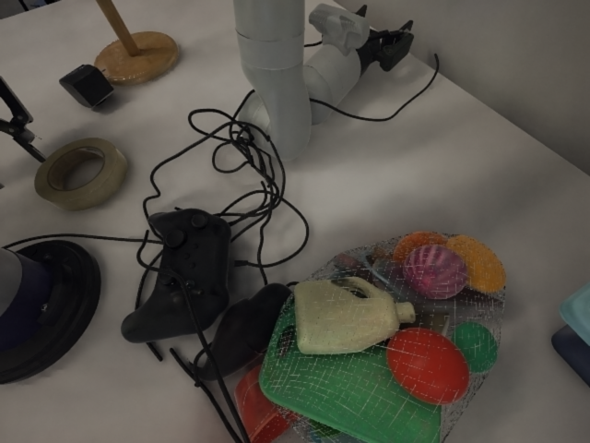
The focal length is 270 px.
[request] What is the direct line distance between the wooden holder near 123,65 and the travel adapter near 95,89?
[reply] 10 cm
[request] What is the direct line distance between point 46,54 and point 39,386?
[reply] 66 cm
[request] What is the direct line distance between point 370,80 and point 71,400?
[reply] 59 cm
[request] What is the direct line distance between point 512,139 and point 278,43?
[reply] 35 cm
[request] Say the depth of the wooden holder near 123,65.
[reply] 51 cm
[request] Which one is less deep in the scene, the travel adapter near 95,89 or point 39,386?
[reply] Point 39,386
